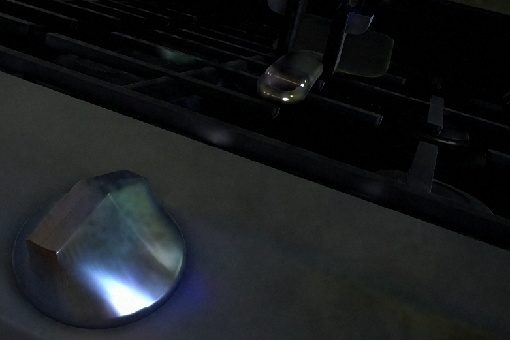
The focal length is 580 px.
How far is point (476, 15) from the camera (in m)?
0.600
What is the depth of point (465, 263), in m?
0.177
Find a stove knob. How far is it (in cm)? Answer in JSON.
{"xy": [107, 247], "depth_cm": 14.1}
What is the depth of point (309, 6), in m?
0.659
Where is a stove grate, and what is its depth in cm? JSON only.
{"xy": [255, 59], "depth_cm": 41.7}
